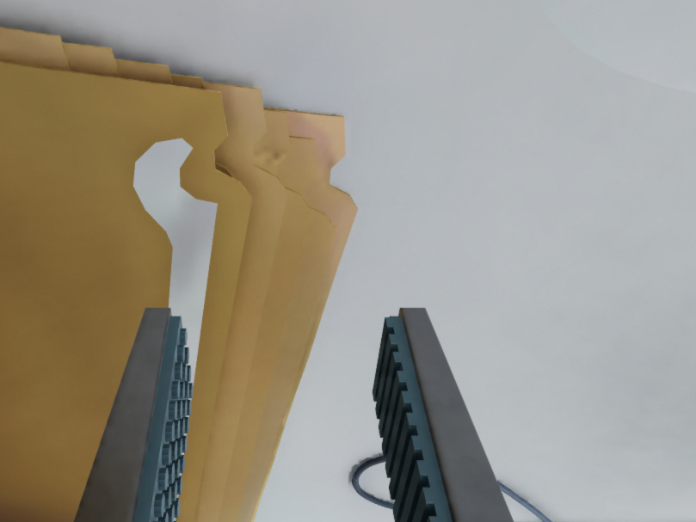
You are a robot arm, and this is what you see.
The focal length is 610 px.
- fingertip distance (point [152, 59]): 8.0 cm.
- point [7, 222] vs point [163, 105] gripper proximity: Point [163, 105].
